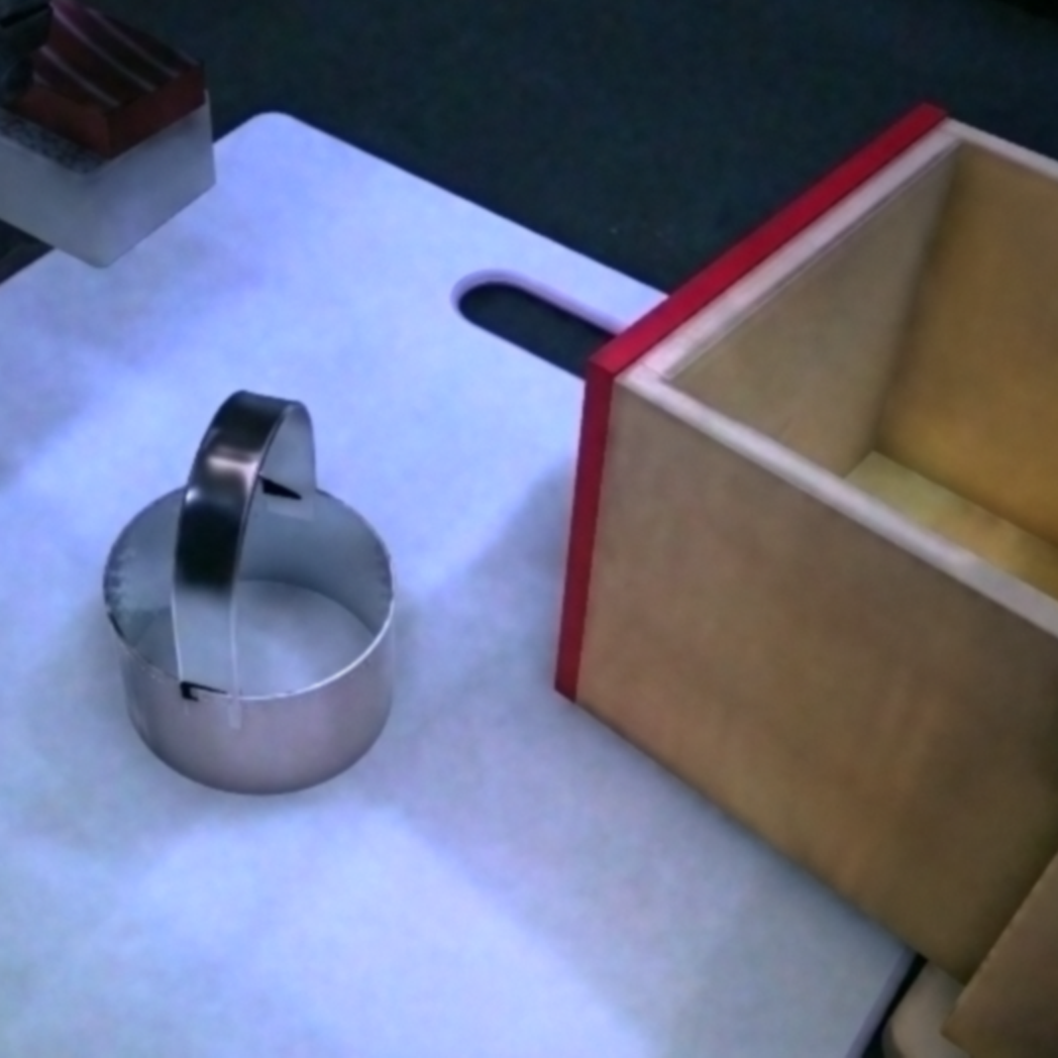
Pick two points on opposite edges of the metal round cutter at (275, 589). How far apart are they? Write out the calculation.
Physical size ≈ 5.9 cm
Edge pixels: (111, 623), (394, 565)
Size in pixels = √((394 − 111)² + (623 − 565)²) = 289 px
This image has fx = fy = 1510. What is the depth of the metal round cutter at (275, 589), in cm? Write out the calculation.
Distance from the camera = focal length × physical size / size in pixels = 1510 × 5.9 / 289 = 30.8 cm
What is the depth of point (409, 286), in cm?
40.8
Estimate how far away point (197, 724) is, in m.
0.28
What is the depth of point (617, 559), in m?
0.28
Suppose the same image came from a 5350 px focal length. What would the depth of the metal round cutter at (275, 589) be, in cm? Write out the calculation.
Distance from the camera = focal length × physical size / size in pixels = 5350 × 5.9 / 289 = 109.2 cm
